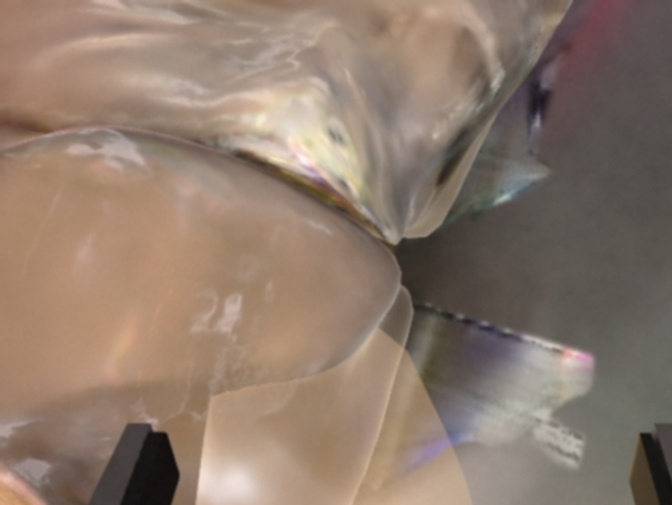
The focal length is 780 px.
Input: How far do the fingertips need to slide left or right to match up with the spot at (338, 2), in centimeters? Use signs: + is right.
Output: -3.0
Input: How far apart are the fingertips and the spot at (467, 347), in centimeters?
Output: 28.6
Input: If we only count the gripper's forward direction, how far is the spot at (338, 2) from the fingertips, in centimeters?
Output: 21.9
